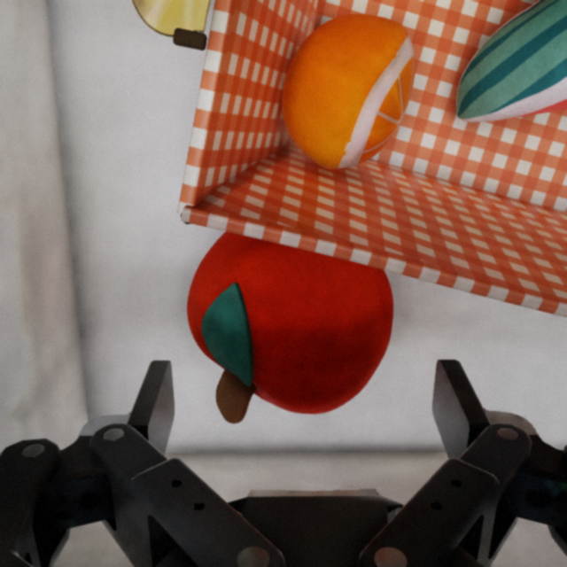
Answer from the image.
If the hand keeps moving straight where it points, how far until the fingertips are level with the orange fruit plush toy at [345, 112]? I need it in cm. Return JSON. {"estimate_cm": 2.2}
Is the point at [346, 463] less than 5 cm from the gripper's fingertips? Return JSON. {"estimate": false}
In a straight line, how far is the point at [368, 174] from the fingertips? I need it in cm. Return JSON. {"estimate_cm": 8.1}
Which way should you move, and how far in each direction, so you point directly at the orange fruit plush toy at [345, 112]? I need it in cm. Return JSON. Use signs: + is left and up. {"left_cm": -1.3, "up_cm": 8.3}
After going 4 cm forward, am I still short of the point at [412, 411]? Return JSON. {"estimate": true}
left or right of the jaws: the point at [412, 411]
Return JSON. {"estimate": "right"}
